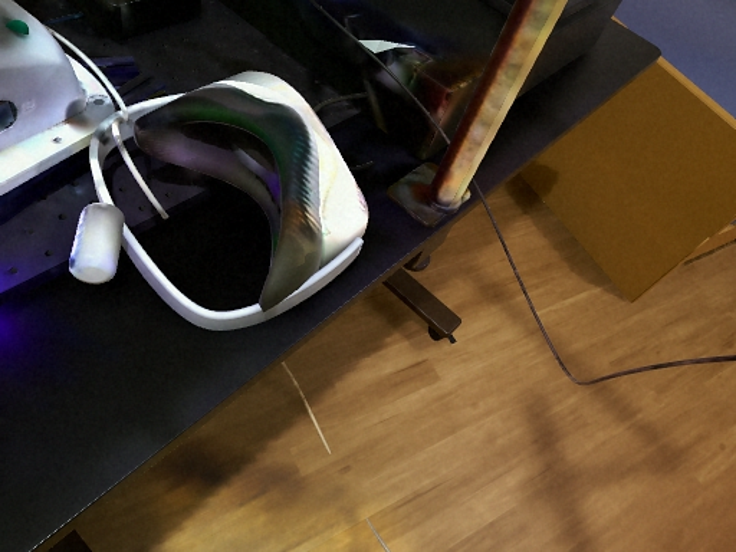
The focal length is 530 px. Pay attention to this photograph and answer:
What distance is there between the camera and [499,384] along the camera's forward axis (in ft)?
4.339

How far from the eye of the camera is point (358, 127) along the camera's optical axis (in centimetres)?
58.0

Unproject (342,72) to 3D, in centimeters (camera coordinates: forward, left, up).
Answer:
(57.2, 2.7, 22.0)

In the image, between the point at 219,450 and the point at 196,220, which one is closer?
the point at 196,220

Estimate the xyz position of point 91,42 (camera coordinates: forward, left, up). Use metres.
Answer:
(0.537, 0.281, 0.237)

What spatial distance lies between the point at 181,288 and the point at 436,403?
938 millimetres

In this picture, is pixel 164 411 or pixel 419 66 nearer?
pixel 164 411

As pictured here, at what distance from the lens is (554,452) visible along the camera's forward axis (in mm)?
1250

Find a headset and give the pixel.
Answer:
(321, 197)

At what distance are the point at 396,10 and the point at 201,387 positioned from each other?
438 mm

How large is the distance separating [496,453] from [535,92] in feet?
2.696

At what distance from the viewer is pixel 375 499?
1.084m

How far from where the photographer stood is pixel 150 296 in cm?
39.8

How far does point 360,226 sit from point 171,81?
0.271 m

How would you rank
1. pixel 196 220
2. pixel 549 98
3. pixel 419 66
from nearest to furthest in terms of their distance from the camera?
pixel 196 220
pixel 419 66
pixel 549 98

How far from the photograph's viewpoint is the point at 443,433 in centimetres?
120.7

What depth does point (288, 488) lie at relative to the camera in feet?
3.459

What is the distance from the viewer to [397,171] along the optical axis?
1.812 ft
